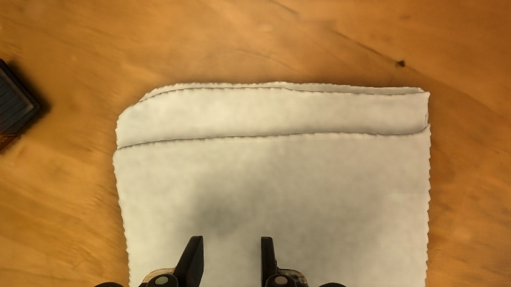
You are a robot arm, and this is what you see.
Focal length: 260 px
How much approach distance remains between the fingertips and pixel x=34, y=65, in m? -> In the pointing direction, the distance still to close between the jaws and pixel x=34, y=65 is 0.040 meters.
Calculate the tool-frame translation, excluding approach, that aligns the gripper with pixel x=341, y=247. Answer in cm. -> Aligning the claw with pixel x=341, y=247 in the end effector's frame takes 7.0 centimeters right and 1.1 centimeters down.
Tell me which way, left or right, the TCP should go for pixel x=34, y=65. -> With respect to the fingers, pixel x=34, y=65 is located on the left.
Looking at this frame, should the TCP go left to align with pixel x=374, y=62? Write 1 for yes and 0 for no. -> 0
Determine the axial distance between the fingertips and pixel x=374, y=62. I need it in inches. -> Depth-wise, along the approach, pixel x=374, y=62 lies in front of the fingers by 1.5 inches.
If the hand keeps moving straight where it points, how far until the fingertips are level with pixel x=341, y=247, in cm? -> The forward distance from the fingertips along the gripper's pointing direction to pixel x=341, y=247 is 2.4 centimeters.
